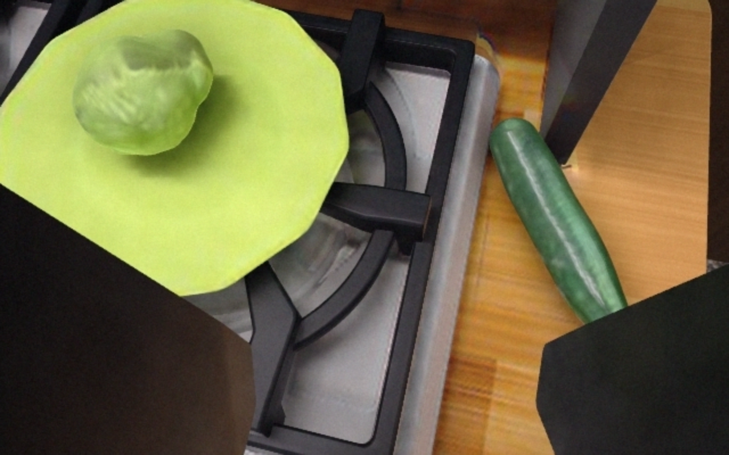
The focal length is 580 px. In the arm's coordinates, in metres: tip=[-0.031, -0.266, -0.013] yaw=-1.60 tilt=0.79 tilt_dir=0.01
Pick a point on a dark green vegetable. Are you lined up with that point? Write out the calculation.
Dark green vegetable: at (560, 211)
Where the gripper would land if lowered straight down: (394, 409)
Gap right in the picture ~ 0.049 m
Gap up in the picture ~ 0.056 m
Picture right, in the arm's axes = (cos(yaw), sin(yaw)) = (cos(-1.60), sin(-1.60)) = (-0.029, -1.000)
Picture up, in the arm's axes = (-sin(yaw), cos(yaw)) = (1.000, -0.029)
Move = gap right * picture right + gap up * picture up = 0.049 * (-0.029, -1.000) + 0.056 * (1.000, -0.029) = (0.055, -0.051) m
Target = tip + move = (-0.031, -0.266) + (0.055, -0.051) = (0.024, -0.317) m
Length of the move = sqrt(0.055**2 + (-0.051)**2) = 0.075 m
Lined up (within 0.02 m)? 0.075 >= 0.02, so no
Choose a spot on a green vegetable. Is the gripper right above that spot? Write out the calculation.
Green vegetable: at (154, 77)
Where the gripper would land if lowered straight down: (394, 409)
Gap right in the picture ~ -0.056 m
Gap up in the picture ~ 0.073 m
Picture right, in the arm's axes = (cos(yaw), sin(yaw)) = (cos(-1.60), sin(-1.60)) = (-0.029, -1.000)
Picture up, in the arm's axes = (-sin(yaw), cos(yaw)) = (1.000, -0.029)
Move = gap right * picture right + gap up * picture up = -0.056 * (-0.029, -1.000) + 0.073 * (1.000, -0.029) = (0.075, 0.054) m
Target = tip + move = (-0.031, -0.266) + (0.075, 0.054) = (0.044, -0.212) m
Length of the move = sqrt(0.075**2 + 0.054**2) = 0.092 m
Lined up (within 0.02 m)? 0.092 >= 0.02, so no
